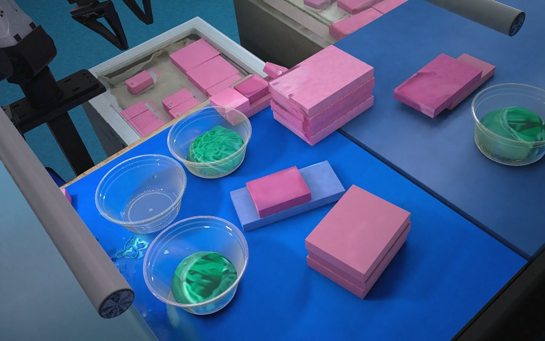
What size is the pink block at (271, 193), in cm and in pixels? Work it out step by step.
True size ≈ 8.4 cm
Opposite edges: (252, 200), (304, 182)
Size in the image = √((304 - 252)² + (200 - 182)²) = 55 px
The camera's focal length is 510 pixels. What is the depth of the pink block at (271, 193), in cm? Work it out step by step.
Distance = focal length × true size / size in the image = 510 × 8.4 / 55 = 77.9 cm
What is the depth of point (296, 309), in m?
0.658
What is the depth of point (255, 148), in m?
0.869
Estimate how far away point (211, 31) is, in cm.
140.9
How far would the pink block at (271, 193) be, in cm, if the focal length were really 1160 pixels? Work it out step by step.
Distance = focal length × true size / size in the image = 1160 × 8.4 / 55 = 177.2 cm
